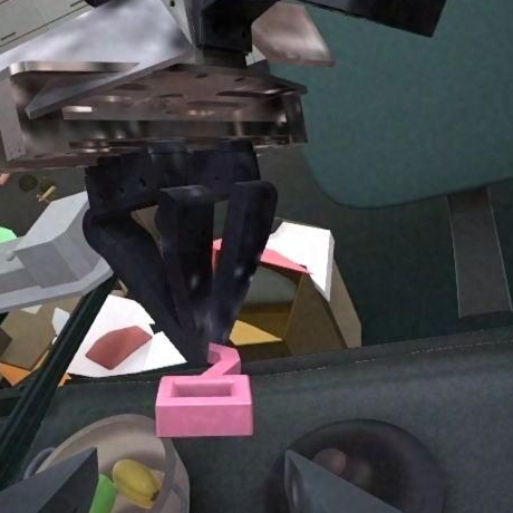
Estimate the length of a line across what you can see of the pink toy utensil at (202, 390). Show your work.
True span ≈ 3.0 cm
Edges: (158, 391), (250, 389)
Apparent span = √((250 − 158)² + (391 − 389)²) = 92 px
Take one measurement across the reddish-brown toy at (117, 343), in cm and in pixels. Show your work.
True span ≈ 9.7 cm
Edges: (95, 362), (139, 326)
Apparent span = √((139 − 95)² + (362 − 326)²) = 57 px
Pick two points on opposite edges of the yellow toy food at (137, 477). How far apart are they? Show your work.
True span ≈ 2.6 cm
Edges: (127, 498), (144, 465)
Apparent span = √((144 − 127)² + (498 − 465)²) = 37 px
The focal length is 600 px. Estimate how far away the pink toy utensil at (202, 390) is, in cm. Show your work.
Distance from the camera = focal length × true span / apparent span = 600 × 3.0 / 92 = 19.6 cm
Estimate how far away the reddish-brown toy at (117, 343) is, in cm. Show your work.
Distance from the camera = focal length × true span / apparent span = 600 × 9.7 / 57 = 102.1 cm
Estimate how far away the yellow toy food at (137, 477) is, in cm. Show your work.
Distance from the camera = focal length × true span / apparent span = 600 × 2.6 / 37 = 42.2 cm
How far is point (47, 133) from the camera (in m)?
0.176
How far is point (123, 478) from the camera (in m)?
0.438
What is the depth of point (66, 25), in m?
0.196
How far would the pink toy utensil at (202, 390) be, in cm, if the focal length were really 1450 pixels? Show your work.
Distance from the camera = focal length × true span / apparent span = 1450 × 3.0 / 92 = 47.3 cm
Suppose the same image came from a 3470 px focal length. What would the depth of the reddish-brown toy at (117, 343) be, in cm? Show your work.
Distance from the camera = focal length × true span / apparent span = 3470 × 9.7 / 57 = 590.5 cm
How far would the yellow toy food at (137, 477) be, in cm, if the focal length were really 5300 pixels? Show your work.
Distance from the camera = focal length × true span / apparent span = 5300 × 2.6 / 37 = 372.4 cm
